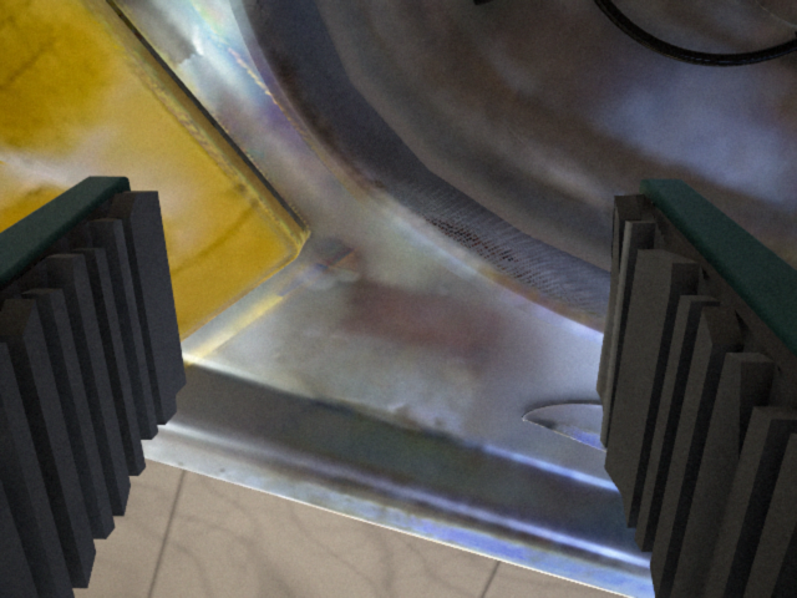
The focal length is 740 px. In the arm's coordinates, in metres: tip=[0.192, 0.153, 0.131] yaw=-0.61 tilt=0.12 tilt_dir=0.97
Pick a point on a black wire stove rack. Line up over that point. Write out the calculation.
Black wire stove rack: pixel (607, 8)
Spot straight below the gripper: (409, 111)
Error right in the picture ≈ 0.074 m
Error up in the picture ≈ 0.036 m
Picture right, in the arm's axes = (cos(yaw), sin(yaw)) = (cos(-0.61), sin(-0.61)) = (0.820, -0.573)
Picture up, in the arm's axes = (-sin(yaw), cos(yaw)) = (0.573, 0.820)
Move = error right × picture right + error up × picture up = 0.074 × (0.820, -0.573) + 0.036 × (0.573, 0.820) = (0.081, -0.013) m
New position = tip + move = (0.192, 0.153) + (0.081, -0.013) = (0.273, 0.140) m
Length of the move = √(0.081² + (-0.013)²) = 0.082 m
Lined up before the move (within 0.02 m)? 0.082 ≥ 0.02, so no
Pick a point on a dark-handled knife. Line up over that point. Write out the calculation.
Dark-handled knife: pixel (559, 416)
Spot straight below the gripper: (409, 111)
Error right in the picture ≈ 0.050 m
Error up in the picture ≈ -0.092 m
Picture right, in the arm's axes = (cos(yaw), sin(yaw)) = (cos(-0.61), sin(-0.61)) = (0.820, -0.573)
Picture up, in the arm's axes = (-sin(yaw), cos(yaw)) = (0.573, 0.820)
Move = error right × picture right + error up × picture up = 0.050 × (0.820, -0.573) + (-0.092) × (0.573, 0.820) = (-0.012, -0.104) m
New position = tip + move = (0.192, 0.153) + (-0.012, -0.104) = (0.180, 0.049) m
Length of the move = √((-0.012)² + (-0.104)²) = 0.105 m
Lined up before the move (within 0.02 m)? 0.105 ≥ 0.02, so no
